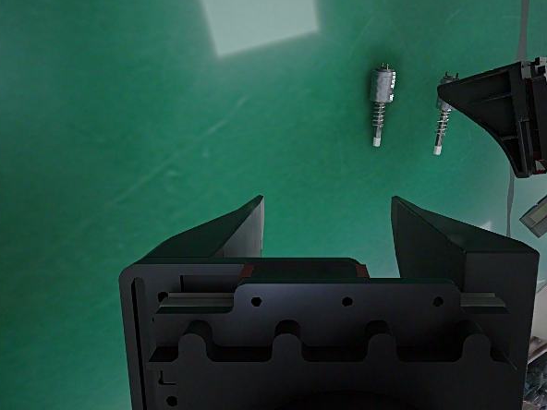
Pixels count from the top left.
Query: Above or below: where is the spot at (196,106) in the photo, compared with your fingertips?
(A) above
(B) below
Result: (A)
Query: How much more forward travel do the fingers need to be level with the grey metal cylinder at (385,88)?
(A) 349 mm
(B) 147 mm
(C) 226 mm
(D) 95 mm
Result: (C)
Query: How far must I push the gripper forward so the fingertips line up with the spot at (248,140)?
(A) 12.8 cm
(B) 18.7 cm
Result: (B)
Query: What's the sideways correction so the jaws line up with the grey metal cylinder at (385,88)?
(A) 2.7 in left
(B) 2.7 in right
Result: (B)
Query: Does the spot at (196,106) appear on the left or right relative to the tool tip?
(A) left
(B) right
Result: (A)
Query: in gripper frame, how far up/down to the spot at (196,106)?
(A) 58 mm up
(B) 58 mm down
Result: (A)
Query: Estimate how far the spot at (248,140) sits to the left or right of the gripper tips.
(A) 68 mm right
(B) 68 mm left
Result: (B)
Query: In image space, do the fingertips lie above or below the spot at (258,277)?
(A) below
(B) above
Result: (B)
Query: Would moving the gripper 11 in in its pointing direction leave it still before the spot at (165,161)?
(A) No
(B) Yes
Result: (A)
